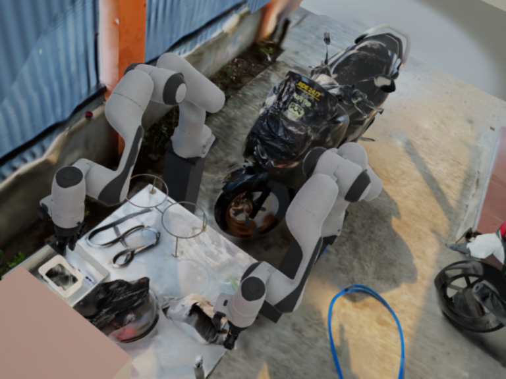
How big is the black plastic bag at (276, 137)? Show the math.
Actual size ≈ 29.2 cm
Opposite edges: (253, 125), (303, 152)
Size in pixels = √((303 - 253)² + (152 - 125)²) = 57 px
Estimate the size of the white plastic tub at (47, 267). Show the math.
Actual size ≈ 13.6 cm
Opposite edges: (48, 261), (77, 290)
Size in pixels = √((77 - 48)² + (290 - 261)²) = 41 px
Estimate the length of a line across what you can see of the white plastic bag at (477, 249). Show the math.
Actual size ≈ 18.1 cm
Opposite edges: (467, 257), (491, 239)
Size in pixels = √((491 - 467)² + (257 - 239)²) = 30 px
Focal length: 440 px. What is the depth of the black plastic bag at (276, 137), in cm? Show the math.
Depth = focal length · actual size / size in pixels = 440 · 29.2 / 57 = 225.4 cm
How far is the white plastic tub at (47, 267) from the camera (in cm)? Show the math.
Depth = focal length · actual size / size in pixels = 440 · 13.6 / 41 = 146.0 cm
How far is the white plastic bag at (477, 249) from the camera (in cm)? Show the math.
Depth = focal length · actual size / size in pixels = 440 · 18.1 / 30 = 265.5 cm
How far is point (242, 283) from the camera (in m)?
1.225
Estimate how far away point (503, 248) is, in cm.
243.3
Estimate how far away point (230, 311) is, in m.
1.305
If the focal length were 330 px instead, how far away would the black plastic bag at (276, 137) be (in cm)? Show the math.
Depth = focal length · actual size / size in pixels = 330 · 29.2 / 57 = 169.1 cm
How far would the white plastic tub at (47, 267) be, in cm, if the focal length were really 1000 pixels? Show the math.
Depth = focal length · actual size / size in pixels = 1000 · 13.6 / 41 = 331.7 cm
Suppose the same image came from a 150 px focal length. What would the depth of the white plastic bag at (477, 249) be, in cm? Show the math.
Depth = focal length · actual size / size in pixels = 150 · 18.1 / 30 = 90.5 cm
